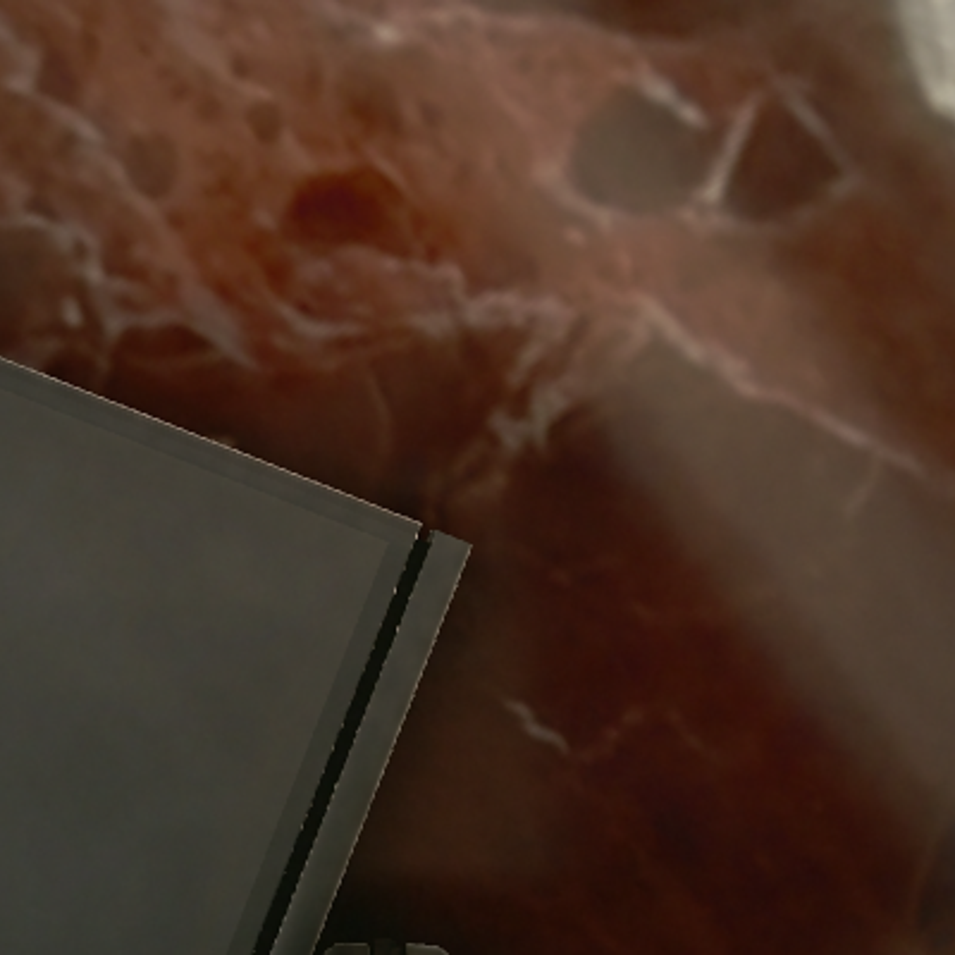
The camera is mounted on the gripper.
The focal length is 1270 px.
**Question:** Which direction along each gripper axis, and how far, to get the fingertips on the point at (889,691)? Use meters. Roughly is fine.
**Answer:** The gripper should go 0.04 m to the right, 0.02 m up and 0.02 m forward.

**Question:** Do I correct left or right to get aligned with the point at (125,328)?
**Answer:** For the point at (125,328), it's left.

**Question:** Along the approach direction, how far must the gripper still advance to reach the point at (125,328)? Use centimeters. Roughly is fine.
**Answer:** 3 cm ahead.

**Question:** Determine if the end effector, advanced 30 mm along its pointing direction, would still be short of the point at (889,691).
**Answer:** No.

